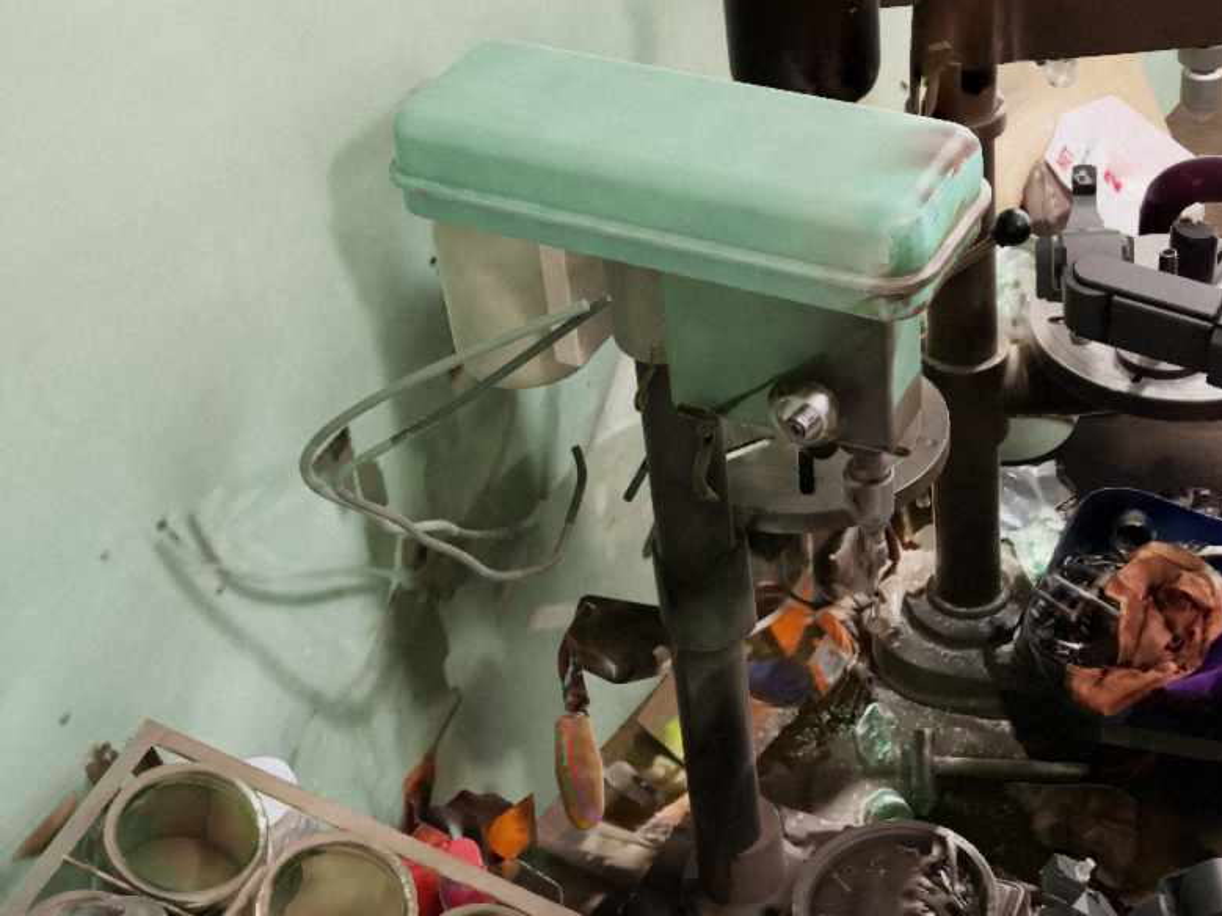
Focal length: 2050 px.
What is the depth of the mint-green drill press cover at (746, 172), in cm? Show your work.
True span ≈ 46.2 cm
Endpoints: (403, 104), (976, 218)
Span in pixels = sqrt((976 - 403)^2 + (218 - 104)^2) = 584 px
Depth = focal length * true span / span in pixels = 2050 * 46.2 / 584 = 162.2 cm
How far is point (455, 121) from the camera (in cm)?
159.2
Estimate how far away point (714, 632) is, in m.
1.874
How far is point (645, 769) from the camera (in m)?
2.350
